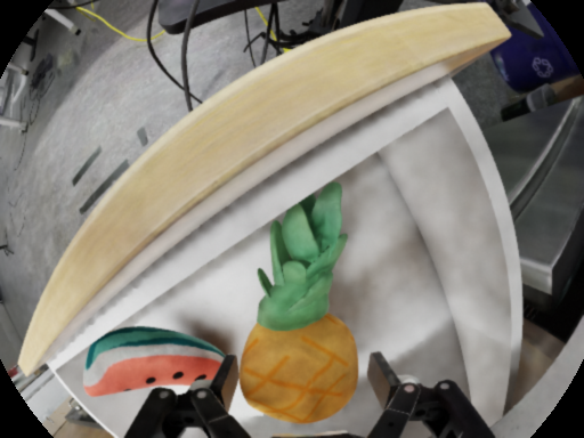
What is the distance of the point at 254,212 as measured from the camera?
0.07 m

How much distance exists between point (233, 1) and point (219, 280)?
23.8cm

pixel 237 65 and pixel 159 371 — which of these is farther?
pixel 237 65

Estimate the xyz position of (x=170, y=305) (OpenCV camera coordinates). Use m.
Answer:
(-0.114, 0.081, 0.177)

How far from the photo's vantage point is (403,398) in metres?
0.07

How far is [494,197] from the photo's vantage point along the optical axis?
72mm

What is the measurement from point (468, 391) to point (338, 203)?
0.39 metres

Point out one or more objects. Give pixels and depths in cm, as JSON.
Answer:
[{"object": "pineapple plush toy", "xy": [297, 337], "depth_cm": 11.1}]

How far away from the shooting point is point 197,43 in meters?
0.79

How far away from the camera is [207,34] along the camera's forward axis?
2.575 ft

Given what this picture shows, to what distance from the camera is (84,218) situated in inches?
34.97

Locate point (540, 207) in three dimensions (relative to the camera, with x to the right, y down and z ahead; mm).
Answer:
(247, -12, 122)

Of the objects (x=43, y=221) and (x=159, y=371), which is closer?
(x=159, y=371)

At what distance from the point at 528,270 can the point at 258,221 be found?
0.20m

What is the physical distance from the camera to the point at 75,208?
0.88m

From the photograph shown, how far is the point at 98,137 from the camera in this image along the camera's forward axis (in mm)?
839

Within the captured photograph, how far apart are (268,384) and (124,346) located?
0.10 metres

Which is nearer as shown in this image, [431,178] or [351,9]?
[431,178]
